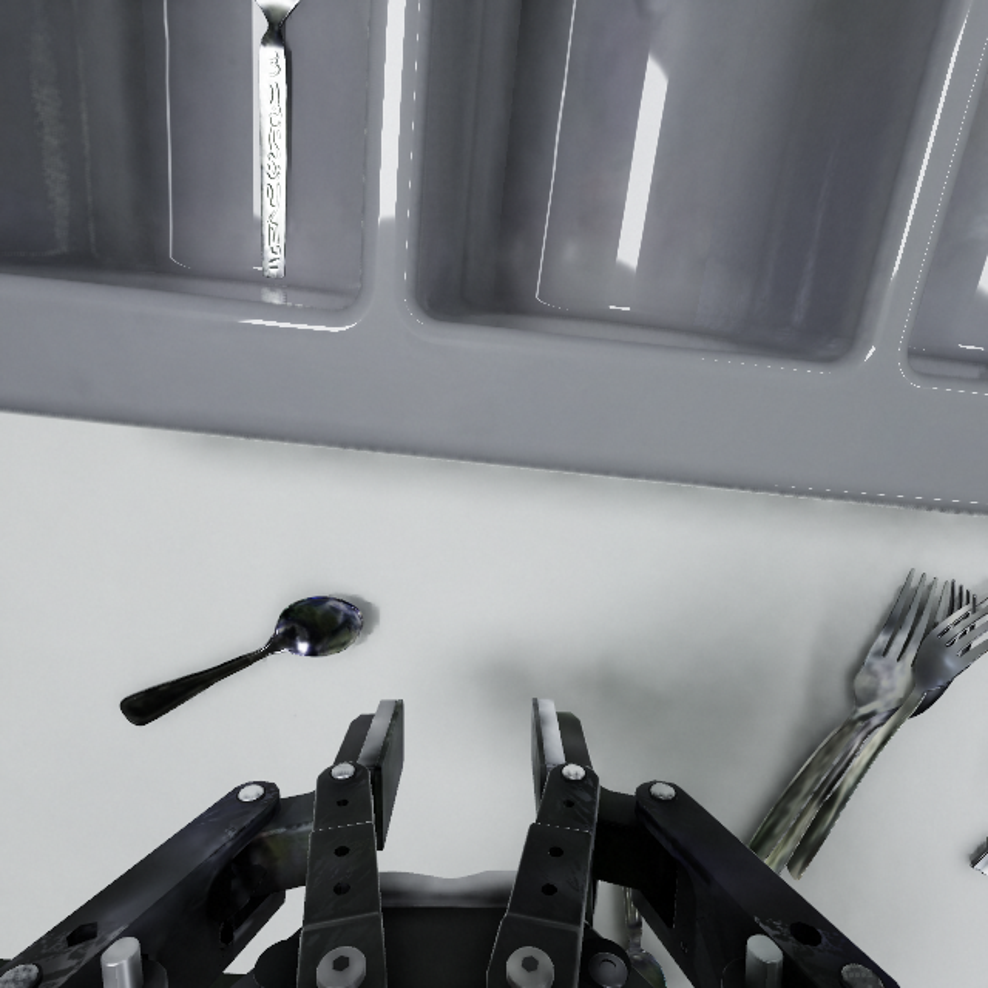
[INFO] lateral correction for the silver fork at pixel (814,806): Right.
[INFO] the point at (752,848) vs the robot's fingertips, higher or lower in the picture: Lower.
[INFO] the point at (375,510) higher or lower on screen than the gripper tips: Higher.
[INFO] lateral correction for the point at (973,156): Right.
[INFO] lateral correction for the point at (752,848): Right.
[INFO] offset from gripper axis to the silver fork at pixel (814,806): Right 16.3 centimeters, then down 9.5 centimeters.
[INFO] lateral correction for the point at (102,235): Left.
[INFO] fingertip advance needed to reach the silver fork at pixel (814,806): 10.0 centimeters.
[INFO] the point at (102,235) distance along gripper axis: 4.3 centimeters.
